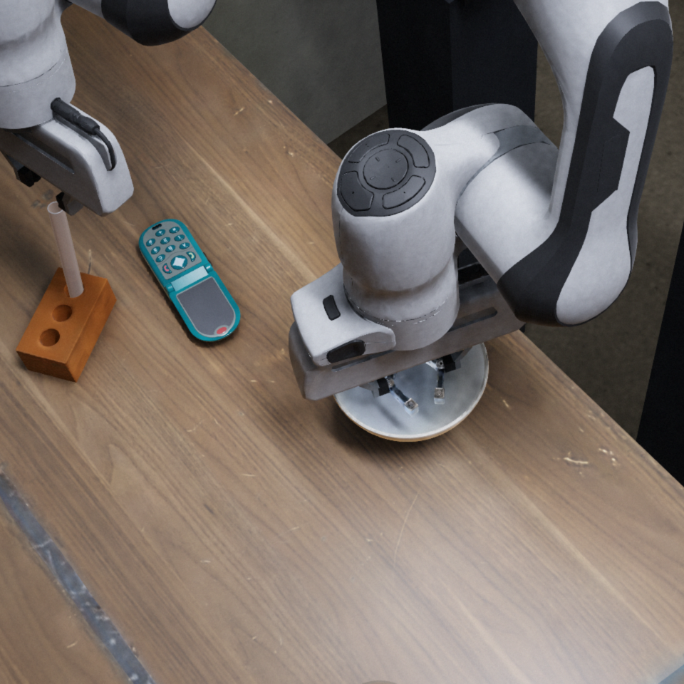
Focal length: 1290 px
In this image, the depth of the clear test tube at (68, 262) is roughly 4.0 ft.
Seen from the camera, the teal flip phone at (198, 299) lies at a depth of 4.1 ft.
